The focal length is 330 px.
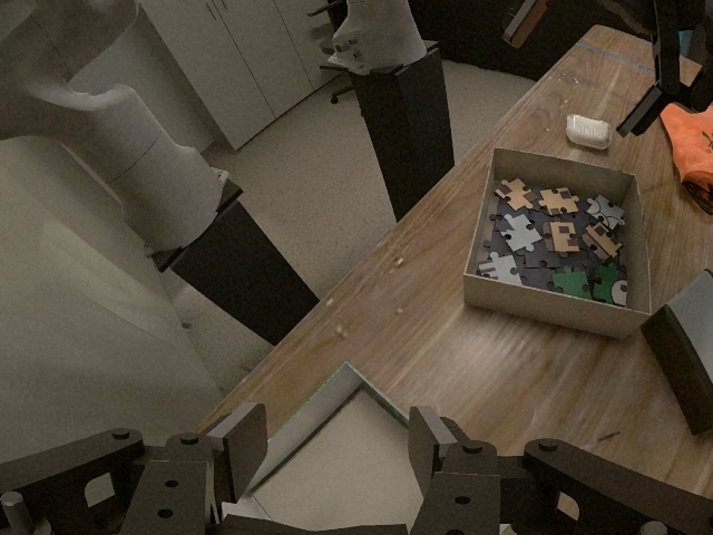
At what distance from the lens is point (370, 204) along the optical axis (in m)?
1.574

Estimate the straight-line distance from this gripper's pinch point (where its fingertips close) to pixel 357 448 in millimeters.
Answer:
145

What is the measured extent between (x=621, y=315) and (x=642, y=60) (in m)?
0.636

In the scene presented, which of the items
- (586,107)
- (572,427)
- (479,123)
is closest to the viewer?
(572,427)

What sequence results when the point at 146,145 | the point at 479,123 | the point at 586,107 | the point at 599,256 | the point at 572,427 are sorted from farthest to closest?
the point at 479,123
the point at 586,107
the point at 146,145
the point at 599,256
the point at 572,427

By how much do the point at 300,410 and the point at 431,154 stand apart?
0.666 meters

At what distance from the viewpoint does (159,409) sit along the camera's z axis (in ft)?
2.556

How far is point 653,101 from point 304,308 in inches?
25.90

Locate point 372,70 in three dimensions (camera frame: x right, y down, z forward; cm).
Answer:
(3.0, -36.9, 54.4)

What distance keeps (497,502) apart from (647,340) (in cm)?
27.7

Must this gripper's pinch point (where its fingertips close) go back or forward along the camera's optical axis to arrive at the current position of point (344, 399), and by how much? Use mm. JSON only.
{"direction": "forward", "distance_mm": 150}

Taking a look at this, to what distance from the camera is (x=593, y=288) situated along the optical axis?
0.230 meters

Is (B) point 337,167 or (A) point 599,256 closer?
(A) point 599,256

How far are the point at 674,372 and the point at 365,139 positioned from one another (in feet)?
6.278

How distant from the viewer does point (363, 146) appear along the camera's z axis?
1.841 m

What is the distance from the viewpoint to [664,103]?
10.7cm

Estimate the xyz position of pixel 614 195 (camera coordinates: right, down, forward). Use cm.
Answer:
(26.4, -7.3, 26.0)

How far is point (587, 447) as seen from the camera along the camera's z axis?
0.589 feet

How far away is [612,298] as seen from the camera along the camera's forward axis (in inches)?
8.48

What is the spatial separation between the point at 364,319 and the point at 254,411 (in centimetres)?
20.0

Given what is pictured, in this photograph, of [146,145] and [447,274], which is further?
[146,145]

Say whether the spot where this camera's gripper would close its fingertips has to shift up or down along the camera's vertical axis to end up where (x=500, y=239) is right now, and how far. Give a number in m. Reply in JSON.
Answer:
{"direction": "up", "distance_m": 0.086}

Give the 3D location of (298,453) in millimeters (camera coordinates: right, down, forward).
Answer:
(-48, 153, 239)

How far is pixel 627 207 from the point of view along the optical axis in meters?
0.245

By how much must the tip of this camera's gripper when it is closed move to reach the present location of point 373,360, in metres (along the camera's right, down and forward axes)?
(0.022, 0.019, 0.164)

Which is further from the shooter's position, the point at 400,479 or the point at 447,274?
the point at 447,274

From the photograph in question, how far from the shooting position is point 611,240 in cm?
24.0
